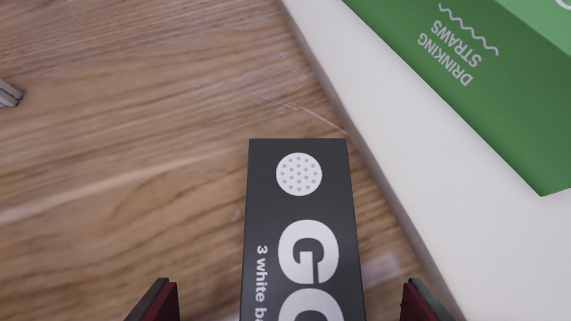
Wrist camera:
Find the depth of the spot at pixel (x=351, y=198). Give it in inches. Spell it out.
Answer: Four inches.
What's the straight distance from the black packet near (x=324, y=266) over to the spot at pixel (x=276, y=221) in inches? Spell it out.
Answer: One inch.
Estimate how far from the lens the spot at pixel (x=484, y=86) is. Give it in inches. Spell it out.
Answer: Five inches.
